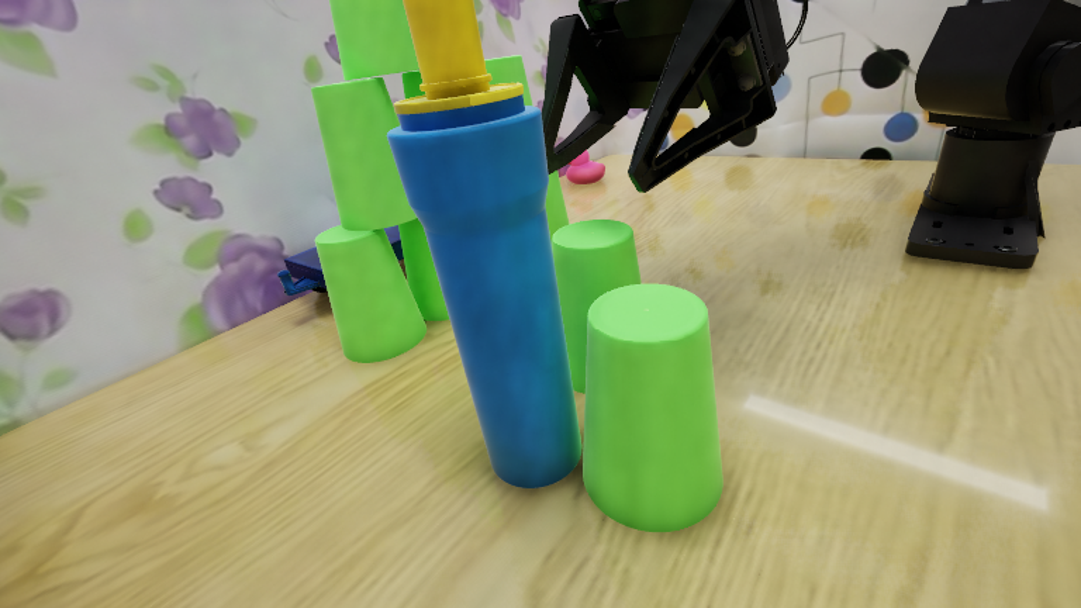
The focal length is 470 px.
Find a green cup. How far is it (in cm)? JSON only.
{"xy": [376, 280], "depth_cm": 30.4}
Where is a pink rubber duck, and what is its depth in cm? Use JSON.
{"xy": [579, 172], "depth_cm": 63.9}
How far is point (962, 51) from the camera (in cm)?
33.0
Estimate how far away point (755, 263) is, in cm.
37.5
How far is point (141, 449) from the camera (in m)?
0.27
